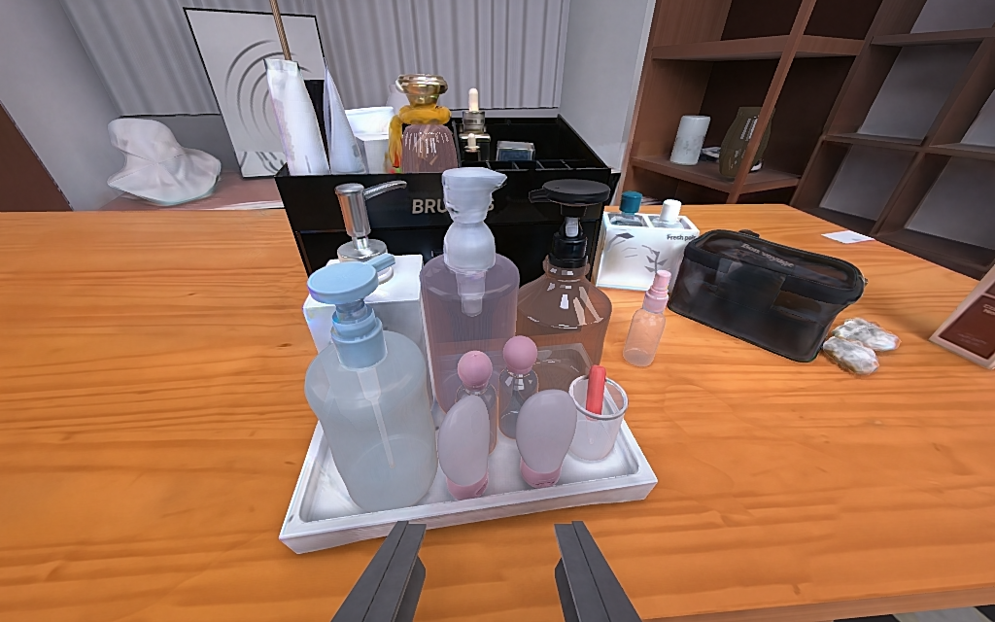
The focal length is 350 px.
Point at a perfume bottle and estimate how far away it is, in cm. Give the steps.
Pixel: (419, 148)
Opposite edges: (388, 139), (452, 137)
Span in the image = sqrt((452 - 388)^2 + (139 - 137)^2) = 64 px
Real span: about 5.7 cm
Depth = focal length * real span / span in the image = 350 * 5.7 / 64 = 31.2 cm
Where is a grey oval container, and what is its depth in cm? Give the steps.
Pixel: (553, 428)
Opposite edges: (515, 434), (571, 442)
Span in the image = sqrt((571 - 515)^2 + (442 - 434)^2) = 57 px
Real span: about 4.0 cm
Depth = focal length * real span / span in the image = 350 * 4.0 / 57 = 24.6 cm
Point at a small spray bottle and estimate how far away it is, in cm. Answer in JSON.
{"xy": [641, 353], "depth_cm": 37.2}
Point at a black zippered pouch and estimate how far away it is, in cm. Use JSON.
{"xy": [799, 306], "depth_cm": 37.5}
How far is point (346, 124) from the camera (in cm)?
28.4
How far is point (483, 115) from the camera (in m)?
0.411
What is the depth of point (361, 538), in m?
0.232
